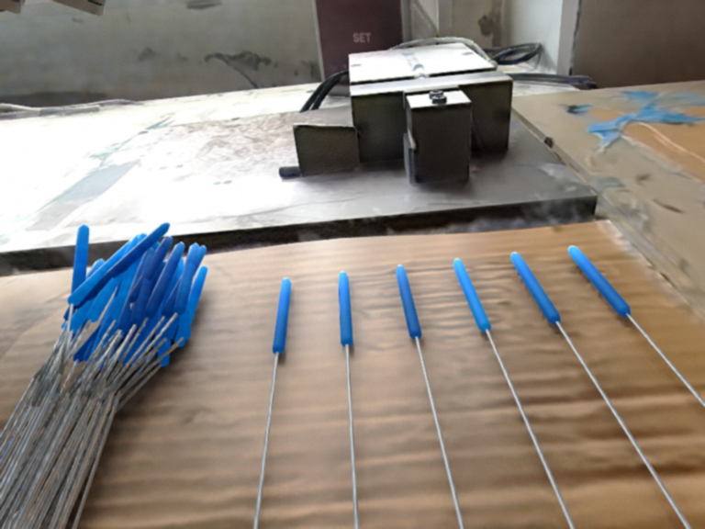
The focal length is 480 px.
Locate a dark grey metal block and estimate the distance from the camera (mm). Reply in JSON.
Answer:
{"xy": [434, 144], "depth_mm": 257}

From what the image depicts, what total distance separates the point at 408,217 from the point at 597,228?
86mm

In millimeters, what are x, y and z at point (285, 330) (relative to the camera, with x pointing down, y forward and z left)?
(24, 177, 24)

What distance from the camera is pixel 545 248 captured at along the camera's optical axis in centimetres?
21.1

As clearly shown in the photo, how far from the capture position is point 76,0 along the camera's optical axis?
20.7 centimetres

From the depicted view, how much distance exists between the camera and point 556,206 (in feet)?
0.77

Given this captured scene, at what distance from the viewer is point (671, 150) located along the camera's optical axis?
276 mm

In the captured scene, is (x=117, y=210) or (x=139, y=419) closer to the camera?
(x=139, y=419)

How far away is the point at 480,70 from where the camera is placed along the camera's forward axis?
1.034ft

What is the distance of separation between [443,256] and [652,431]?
0.339 ft

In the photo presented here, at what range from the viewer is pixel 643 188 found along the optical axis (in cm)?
23.7

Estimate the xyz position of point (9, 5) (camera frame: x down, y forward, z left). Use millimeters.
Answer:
(-111, 209, 148)

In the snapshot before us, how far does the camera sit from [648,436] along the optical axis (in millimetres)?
128

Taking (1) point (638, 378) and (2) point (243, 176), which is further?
(2) point (243, 176)

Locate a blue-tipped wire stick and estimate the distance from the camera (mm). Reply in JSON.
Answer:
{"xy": [278, 336], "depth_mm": 171}

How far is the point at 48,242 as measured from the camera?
25.0 centimetres

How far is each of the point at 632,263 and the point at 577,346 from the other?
6.2 cm

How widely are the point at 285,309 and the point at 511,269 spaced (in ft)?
0.31

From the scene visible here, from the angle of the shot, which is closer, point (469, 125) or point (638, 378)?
point (638, 378)
